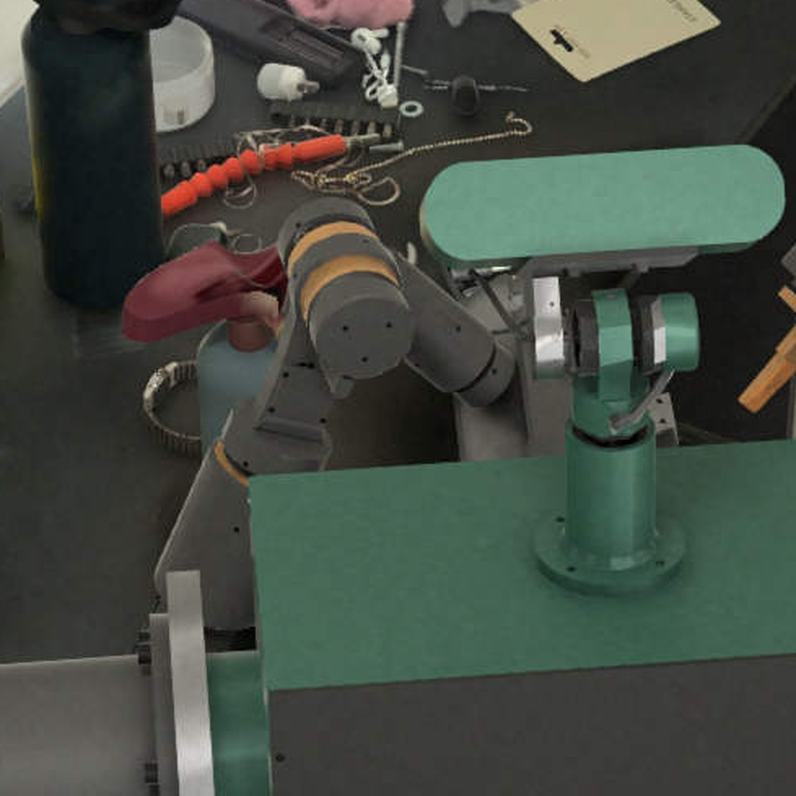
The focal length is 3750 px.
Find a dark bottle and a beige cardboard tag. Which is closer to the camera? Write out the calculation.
Dark bottle: pixel (80, 251), depth ≈ 244.5 cm
Beige cardboard tag: pixel (599, 8), depth ≈ 271.5 cm
Comparison: 244.5 < 271.5
Closer to the camera: dark bottle
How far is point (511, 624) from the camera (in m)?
1.634
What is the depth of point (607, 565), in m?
1.655
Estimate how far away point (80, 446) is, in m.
2.385
